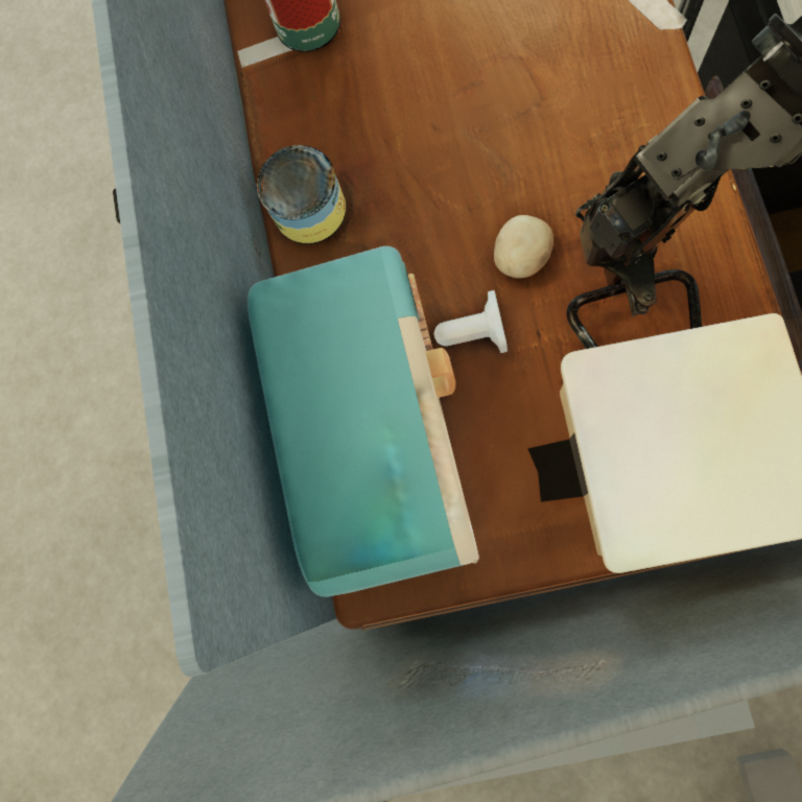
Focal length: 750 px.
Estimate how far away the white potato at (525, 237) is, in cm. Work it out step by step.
Real span ≈ 5.2 cm
Edge pixels: (515, 277), (531, 216)
Apparent span = √((531 - 515)² + (277 - 216)²) = 63 px
Distance from the camera = focal length × real span / apparent span = 750 × 5.2 / 63 = 61.9 cm
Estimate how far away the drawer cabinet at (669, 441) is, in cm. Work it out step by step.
Real span ≈ 14.6 cm
Edge pixels: (650, 337), (692, 559)
Apparent span = √((692 - 650)² + (559 - 337)²) = 226 px
Distance from the camera = focal length × real span / apparent span = 750 × 14.6 / 226 = 48.5 cm
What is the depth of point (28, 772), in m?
1.238
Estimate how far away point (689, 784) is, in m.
1.128
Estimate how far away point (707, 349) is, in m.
0.498
